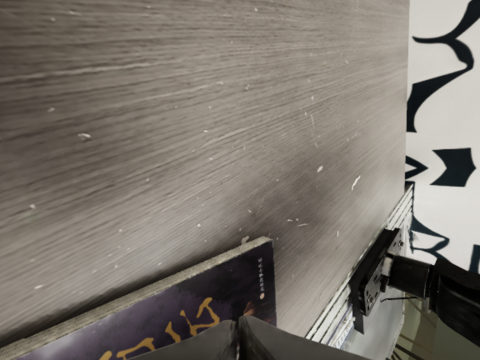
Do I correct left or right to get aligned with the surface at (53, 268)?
left
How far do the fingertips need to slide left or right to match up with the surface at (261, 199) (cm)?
right 2.3 centimeters
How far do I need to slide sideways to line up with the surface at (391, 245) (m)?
right 0.310 meters
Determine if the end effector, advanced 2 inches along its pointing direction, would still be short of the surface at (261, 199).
yes
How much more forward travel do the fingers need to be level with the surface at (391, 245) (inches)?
12.3 inches
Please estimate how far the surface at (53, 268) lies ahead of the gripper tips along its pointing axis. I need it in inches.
1.1 inches
